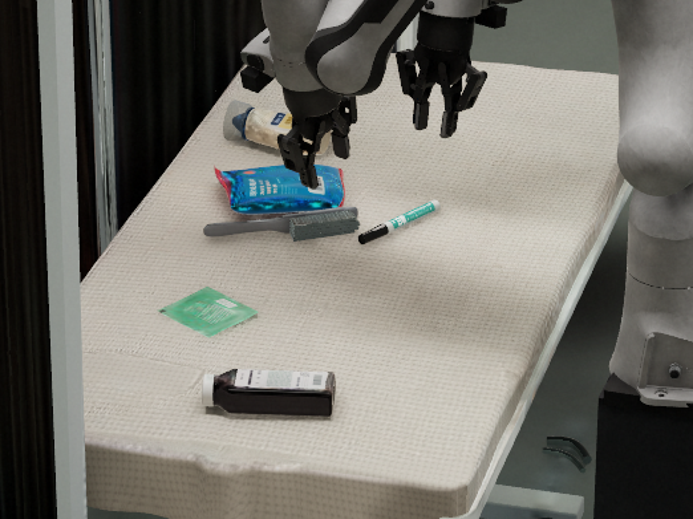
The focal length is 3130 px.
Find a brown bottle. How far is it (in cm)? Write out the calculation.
Pixel: (295, 397)
Endpoints: (212, 390), (334, 394)
Apparent span = √((334 − 212)² + (394 − 390)²) = 122 px
True span ≈ 14.8 cm
Distance from the camera = focal length × true span ÷ apparent span = 3130 × 14.8 ÷ 122 = 379.7 cm
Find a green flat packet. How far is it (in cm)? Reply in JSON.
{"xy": [198, 313], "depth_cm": 398.8}
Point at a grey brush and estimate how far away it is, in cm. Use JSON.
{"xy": [298, 222], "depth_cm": 418.5}
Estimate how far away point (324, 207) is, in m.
4.253
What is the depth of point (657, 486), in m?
3.865
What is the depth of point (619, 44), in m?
3.667
